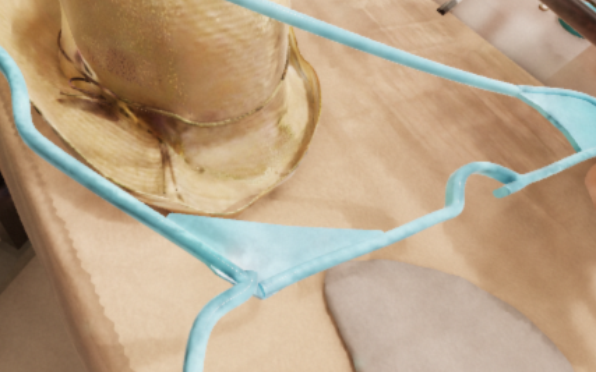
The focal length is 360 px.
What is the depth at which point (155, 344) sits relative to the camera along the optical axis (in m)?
0.204

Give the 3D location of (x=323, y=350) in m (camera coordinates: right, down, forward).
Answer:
(0.012, 0.114, 0.252)

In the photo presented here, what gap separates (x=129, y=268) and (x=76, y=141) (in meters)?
0.099

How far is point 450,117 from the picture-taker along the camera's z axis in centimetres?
46.8

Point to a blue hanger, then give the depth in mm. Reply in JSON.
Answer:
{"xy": [291, 251], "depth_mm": 127}

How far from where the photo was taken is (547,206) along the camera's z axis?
1.448ft

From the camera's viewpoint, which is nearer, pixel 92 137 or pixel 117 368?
pixel 117 368

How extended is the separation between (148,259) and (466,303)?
0.810ft

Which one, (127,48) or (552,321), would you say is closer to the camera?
(127,48)

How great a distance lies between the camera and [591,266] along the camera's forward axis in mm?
414

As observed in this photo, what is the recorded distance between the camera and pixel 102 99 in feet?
0.805

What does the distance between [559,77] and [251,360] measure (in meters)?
0.638

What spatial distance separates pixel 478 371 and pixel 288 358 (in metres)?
0.135

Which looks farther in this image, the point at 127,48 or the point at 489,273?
the point at 489,273

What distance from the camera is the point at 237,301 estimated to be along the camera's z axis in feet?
0.350

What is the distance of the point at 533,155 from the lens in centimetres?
49.1

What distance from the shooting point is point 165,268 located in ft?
0.757

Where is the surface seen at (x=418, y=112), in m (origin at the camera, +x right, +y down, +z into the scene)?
(0.118, -0.079, 0.450)
